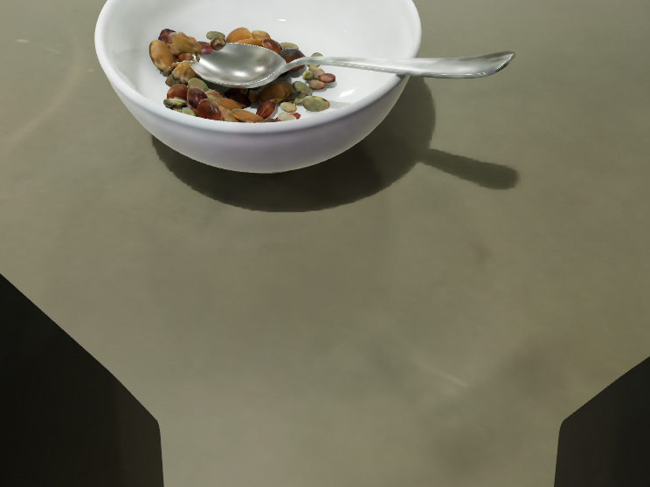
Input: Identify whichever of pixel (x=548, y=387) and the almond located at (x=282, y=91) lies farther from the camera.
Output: the almond located at (x=282, y=91)
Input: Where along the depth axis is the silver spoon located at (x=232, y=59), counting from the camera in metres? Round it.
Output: 0.41 metres
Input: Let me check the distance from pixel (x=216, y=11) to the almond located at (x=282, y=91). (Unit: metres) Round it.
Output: 0.07 metres
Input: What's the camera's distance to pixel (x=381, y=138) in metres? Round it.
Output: 0.41 metres
